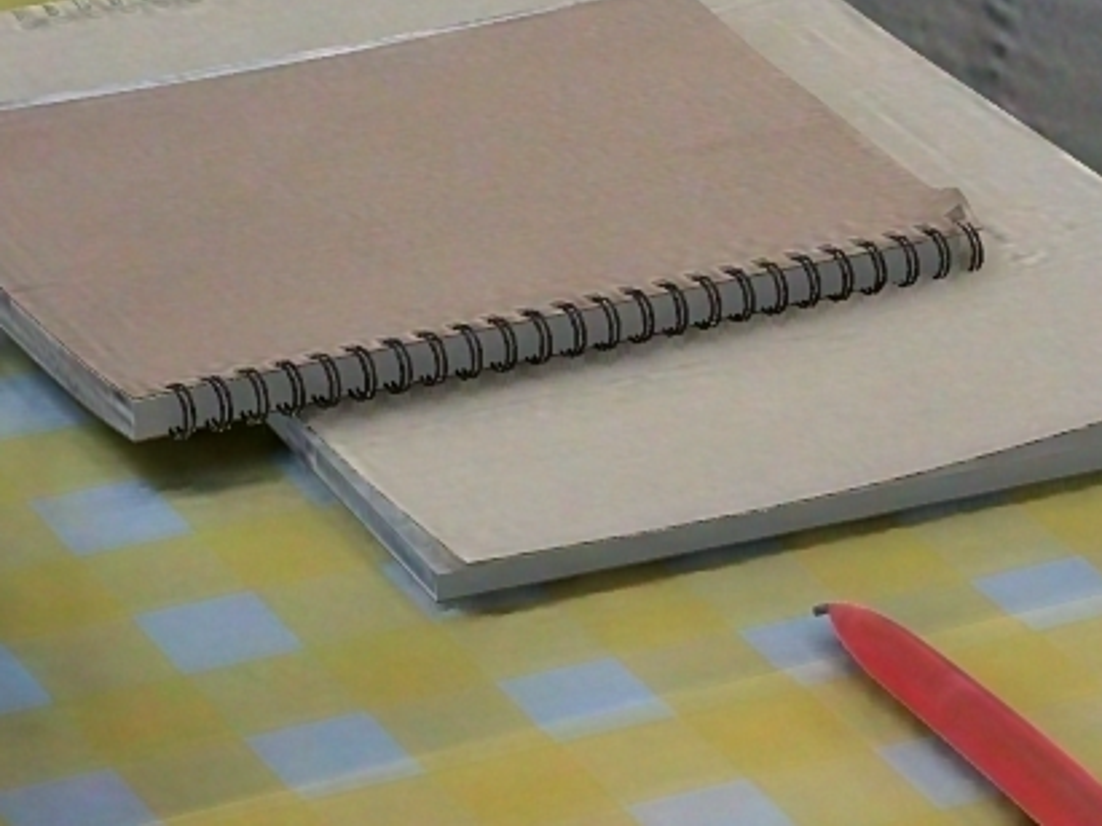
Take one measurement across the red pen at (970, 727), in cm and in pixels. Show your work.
Real size ≈ 1.3 cm
Endpoints: (953, 747), (997, 697)
Apparent size = √((997 - 953)² + (747 - 697)²) = 67 px
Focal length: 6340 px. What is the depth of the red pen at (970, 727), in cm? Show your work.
Distance = focal length × real size / apparent size = 6340 × 1.3 / 67 = 123.0 cm
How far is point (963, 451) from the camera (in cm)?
135.9
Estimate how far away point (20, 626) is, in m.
1.290
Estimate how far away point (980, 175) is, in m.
1.488
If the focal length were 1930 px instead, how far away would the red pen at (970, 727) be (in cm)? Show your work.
Distance = focal length × real size / apparent size = 1930 × 1.3 / 67 = 37.4 cm
